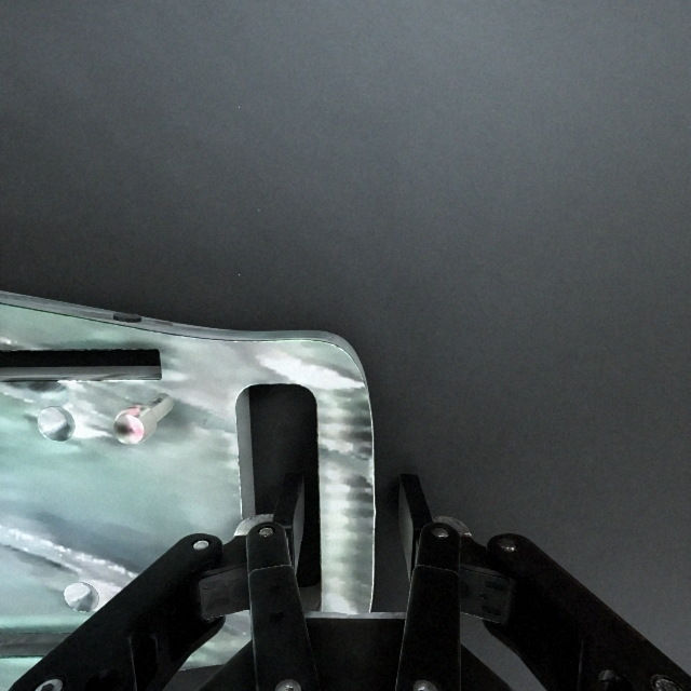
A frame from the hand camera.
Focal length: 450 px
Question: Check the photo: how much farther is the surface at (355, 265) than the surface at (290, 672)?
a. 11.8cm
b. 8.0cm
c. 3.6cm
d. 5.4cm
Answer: b.

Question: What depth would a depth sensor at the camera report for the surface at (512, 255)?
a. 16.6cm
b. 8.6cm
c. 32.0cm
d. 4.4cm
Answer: a.

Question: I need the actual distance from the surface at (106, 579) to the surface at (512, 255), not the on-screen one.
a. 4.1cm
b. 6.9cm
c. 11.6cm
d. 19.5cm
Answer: d.

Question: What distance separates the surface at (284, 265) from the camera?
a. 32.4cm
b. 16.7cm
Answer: b.

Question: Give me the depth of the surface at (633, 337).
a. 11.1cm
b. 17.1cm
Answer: b.

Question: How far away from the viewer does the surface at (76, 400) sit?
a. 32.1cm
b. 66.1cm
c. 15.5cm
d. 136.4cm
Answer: c.

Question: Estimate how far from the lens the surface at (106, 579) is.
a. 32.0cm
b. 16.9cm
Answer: b.

